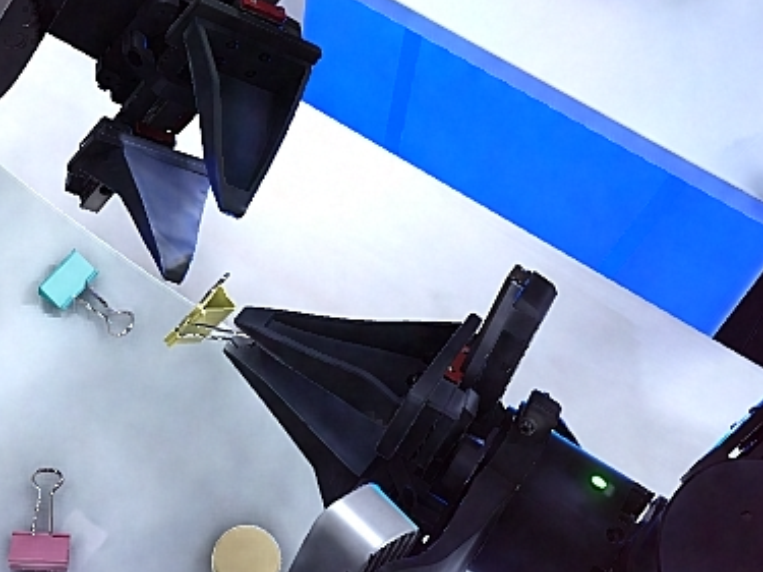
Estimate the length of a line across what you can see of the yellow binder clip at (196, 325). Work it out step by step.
Actual size ≈ 2.6 cm
Endpoints: (164, 338), (231, 313)
Size in the image = √((231 - 164)² + (338 - 313)²) = 72 px
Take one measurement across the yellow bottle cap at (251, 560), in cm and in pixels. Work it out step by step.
Actual size ≈ 3.0 cm
Endpoints: (212, 560), (280, 560)
Size in the image = 280 - 212 = 68 px
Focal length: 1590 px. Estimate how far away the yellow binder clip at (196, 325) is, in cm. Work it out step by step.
Distance = focal length × actual size / size in the image = 1590 × 2.6 / 72 = 57.4 cm
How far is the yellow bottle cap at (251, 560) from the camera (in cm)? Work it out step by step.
Distance = focal length × actual size / size in the image = 1590 × 3.0 / 68 = 70.1 cm
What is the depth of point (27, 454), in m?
0.725
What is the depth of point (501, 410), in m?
0.547
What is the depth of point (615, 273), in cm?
130.7
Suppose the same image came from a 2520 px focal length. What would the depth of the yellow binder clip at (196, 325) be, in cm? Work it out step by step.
Distance = focal length × actual size / size in the image = 2520 × 2.6 / 72 = 91.0 cm
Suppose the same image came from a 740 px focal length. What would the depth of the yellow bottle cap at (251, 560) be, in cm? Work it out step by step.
Distance = focal length × actual size / size in the image = 740 × 3.0 / 68 = 32.6 cm
